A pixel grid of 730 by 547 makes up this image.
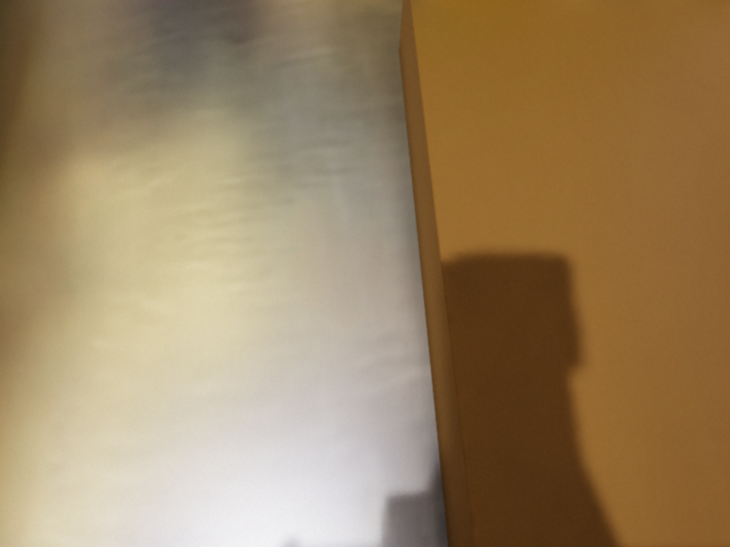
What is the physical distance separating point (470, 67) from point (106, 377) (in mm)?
138

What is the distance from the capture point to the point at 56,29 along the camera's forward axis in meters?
0.211

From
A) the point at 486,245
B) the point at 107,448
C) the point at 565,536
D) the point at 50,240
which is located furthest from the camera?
the point at 50,240

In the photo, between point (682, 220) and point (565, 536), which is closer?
point (565, 536)

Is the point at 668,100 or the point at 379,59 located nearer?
the point at 668,100

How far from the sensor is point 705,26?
0.161 meters

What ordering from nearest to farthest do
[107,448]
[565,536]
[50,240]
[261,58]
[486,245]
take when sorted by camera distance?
[565,536]
[486,245]
[107,448]
[50,240]
[261,58]

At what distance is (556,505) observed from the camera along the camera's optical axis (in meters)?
0.111

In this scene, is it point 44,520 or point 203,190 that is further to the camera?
point 203,190

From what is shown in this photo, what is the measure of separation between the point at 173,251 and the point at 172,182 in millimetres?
26

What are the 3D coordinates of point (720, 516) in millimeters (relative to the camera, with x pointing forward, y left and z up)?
(110, -68, -46)

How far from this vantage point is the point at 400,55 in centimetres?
20.5

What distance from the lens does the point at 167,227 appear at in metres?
0.179

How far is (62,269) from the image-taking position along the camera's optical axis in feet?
0.570

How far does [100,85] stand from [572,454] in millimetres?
198

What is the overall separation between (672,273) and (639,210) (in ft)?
0.057

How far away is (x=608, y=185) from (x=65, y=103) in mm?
187

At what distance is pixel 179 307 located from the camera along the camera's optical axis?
6.67 inches

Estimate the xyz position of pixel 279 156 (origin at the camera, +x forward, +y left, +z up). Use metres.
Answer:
(0.190, 0.030, 0.042)

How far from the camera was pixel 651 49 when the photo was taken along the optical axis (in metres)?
0.157

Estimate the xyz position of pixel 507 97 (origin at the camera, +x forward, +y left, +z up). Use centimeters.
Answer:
(15.0, -4.0, 4.9)

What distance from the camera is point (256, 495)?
0.151 metres
